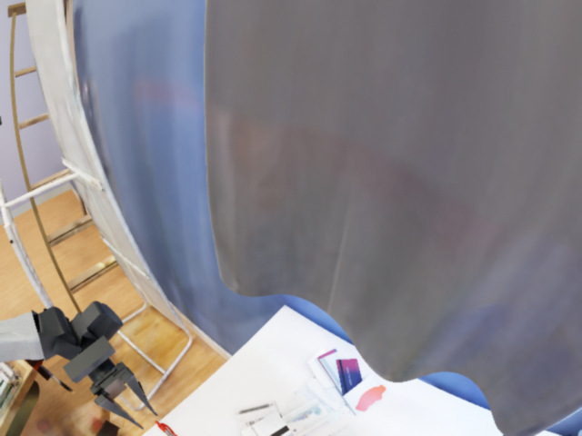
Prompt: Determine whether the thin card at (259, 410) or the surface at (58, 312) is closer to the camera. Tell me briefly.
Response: The surface at (58, 312).

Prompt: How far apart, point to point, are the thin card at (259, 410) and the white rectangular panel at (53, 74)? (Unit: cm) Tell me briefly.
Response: 93.7 cm or so.

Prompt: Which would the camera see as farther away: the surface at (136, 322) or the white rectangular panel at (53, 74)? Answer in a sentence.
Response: The surface at (136, 322) is deeper.

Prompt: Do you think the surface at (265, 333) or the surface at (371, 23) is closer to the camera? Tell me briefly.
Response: Closer: the surface at (371, 23)

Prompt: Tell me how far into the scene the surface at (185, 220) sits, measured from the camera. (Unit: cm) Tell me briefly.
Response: About 80.0 cm.

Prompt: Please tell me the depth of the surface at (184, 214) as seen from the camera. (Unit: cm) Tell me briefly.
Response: Roughly 78.9 cm from the viewpoint.

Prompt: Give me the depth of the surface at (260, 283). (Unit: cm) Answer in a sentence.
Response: That's 50.0 cm.

